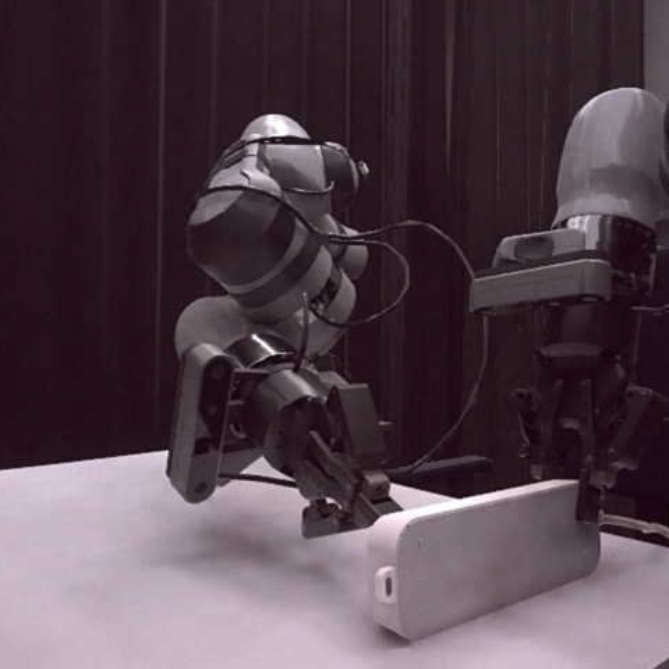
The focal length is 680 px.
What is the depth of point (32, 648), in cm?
37.4
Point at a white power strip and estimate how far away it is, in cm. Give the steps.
Position in the image: (425, 591)
Opposite edges: (473, 496), (497, 610)
Span in pixels = sqrt((497 - 473)**2 + (610 - 496)**2) = 116 px
Real span ~ 7.3 cm
Depth = focal length * real span / span in pixels = 680 * 7.3 / 116 = 42.8 cm
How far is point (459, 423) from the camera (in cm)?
55.9
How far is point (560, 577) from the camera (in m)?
0.483
